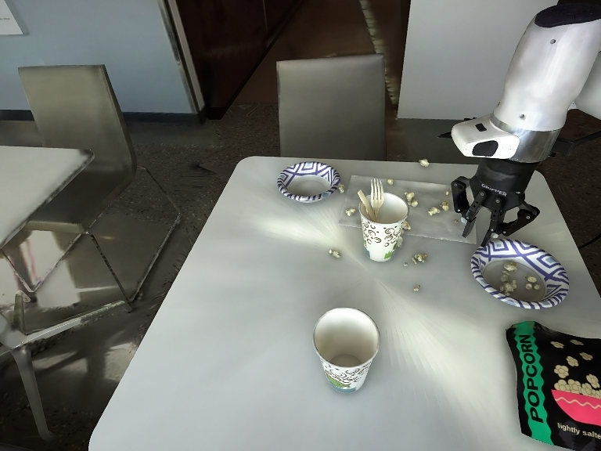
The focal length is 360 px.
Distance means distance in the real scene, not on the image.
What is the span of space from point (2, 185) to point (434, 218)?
1.14 meters

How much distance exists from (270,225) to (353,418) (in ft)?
1.40

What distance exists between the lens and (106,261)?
4.660 ft

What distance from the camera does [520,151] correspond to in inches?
19.19

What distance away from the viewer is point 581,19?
1.297 ft

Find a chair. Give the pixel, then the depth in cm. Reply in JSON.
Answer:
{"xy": [83, 99], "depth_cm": 149.9}

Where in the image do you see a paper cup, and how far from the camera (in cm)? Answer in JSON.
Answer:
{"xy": [385, 247], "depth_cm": 67.2}

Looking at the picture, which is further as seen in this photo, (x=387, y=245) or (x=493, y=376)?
(x=387, y=245)

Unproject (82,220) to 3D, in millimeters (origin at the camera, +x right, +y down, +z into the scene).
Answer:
(-783, -18, 1307)

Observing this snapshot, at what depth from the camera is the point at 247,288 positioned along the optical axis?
2.259 feet

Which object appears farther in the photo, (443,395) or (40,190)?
(40,190)

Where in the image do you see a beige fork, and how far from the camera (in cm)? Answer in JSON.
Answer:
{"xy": [376, 203], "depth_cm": 68.0}

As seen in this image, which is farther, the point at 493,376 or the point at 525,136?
the point at 493,376

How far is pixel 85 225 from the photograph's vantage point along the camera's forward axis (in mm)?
1316

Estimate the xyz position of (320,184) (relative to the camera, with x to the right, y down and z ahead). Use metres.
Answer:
(0.049, -0.102, 0.900)

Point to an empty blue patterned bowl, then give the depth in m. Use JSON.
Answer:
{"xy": [304, 181], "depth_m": 0.915}

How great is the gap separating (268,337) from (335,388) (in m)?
0.14

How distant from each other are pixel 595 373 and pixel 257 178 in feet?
2.46

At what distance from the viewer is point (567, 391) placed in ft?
1.53

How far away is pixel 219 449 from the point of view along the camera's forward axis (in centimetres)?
49.5

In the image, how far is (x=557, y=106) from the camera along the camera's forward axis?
447 mm
